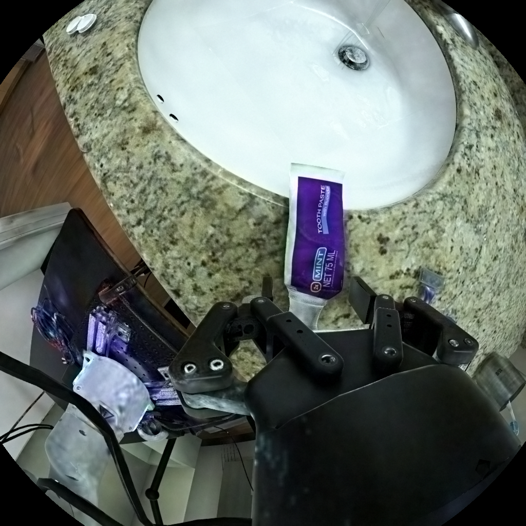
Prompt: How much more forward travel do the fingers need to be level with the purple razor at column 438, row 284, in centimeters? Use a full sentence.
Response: In the gripper's forward direction, the gap from the tips to the purple razor at column 438, row 284 measures 1.5 centimeters.

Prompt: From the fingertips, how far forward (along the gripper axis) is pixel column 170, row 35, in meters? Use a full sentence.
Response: Only counting the approach direction, pixel column 170, row 35 is forward of the fingertip plane by 0.090 meters.

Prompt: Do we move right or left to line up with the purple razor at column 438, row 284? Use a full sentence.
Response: In this image, the purple razor at column 438, row 284 sits on the gripper's right.

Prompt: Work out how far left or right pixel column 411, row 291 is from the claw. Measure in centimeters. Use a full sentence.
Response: In the left-right direction, pixel column 411, row 291 is displaced from the claw by 12.2 centimeters to the right.

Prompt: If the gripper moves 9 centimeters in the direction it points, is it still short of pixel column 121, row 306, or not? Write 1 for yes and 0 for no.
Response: 1

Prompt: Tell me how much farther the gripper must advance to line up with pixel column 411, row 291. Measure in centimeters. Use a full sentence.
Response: The approach-axis offset between the TCP and pixel column 411, row 291 is 2.5 centimeters.

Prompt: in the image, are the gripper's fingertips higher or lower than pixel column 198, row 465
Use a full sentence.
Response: The gripper's fingertips are higher in the image.

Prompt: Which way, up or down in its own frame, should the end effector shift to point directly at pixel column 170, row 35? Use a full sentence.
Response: In gripper coordinates, pointing straight at pixel column 170, row 35 requires the gripper to move up.

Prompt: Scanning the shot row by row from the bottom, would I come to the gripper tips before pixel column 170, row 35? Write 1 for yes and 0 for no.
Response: 1.

